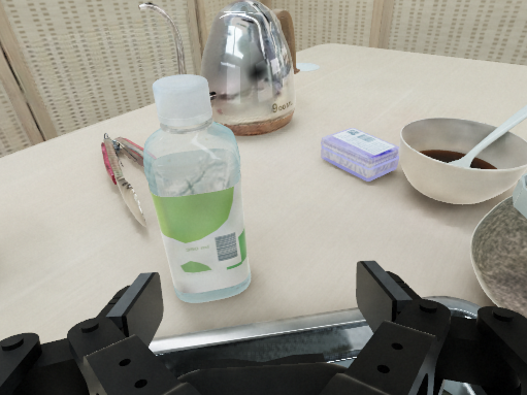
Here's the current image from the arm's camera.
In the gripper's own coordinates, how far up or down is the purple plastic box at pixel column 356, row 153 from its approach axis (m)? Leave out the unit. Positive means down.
-0.044
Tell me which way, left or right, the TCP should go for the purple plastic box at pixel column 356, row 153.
right
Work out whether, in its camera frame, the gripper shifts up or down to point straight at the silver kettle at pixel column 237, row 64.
up
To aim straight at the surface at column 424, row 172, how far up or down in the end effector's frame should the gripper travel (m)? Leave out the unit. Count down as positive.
-0.029
